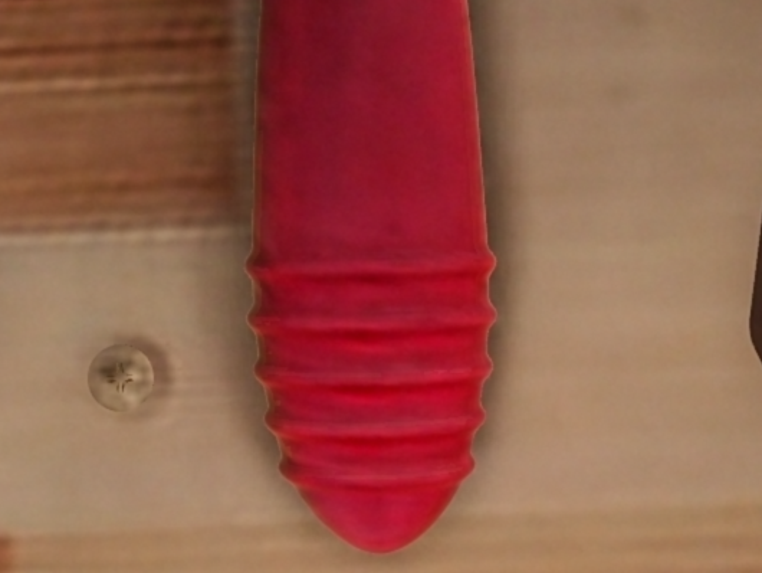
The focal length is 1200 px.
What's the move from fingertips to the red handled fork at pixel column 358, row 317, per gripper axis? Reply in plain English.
Reaching the red handled fork means the fingers travel 0.2 cm to the left, 1.6 cm down and 1.9 cm forward.
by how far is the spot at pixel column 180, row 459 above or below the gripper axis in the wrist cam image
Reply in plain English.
To line the gripper up with the spot at pixel column 180, row 459 in its own frame, it must move 3.8 cm down.
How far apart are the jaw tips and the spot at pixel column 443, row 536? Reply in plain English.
Right now, the spot at pixel column 443, row 536 is 5.1 cm from the gripper tips.
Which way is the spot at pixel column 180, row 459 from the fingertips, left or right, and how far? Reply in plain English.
The left-right offset of the spot at pixel column 180, row 459 with respect to the end effector is 2.1 cm to the left.
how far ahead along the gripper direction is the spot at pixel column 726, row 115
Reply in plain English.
Only counting the approach direction, the spot at pixel column 726, row 115 is forward of the fingertip plane by 4.1 cm.
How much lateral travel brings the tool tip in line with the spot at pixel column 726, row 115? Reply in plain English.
Lining my fingers up with the spot at pixel column 726, row 115 takes a sideways move of 3.6 cm to the right.
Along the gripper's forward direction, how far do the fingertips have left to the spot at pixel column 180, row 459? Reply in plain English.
The forward offset of the spot at pixel column 180, row 459 from the gripper's fingertips along the gripper's pointing direction is 2.7 cm.
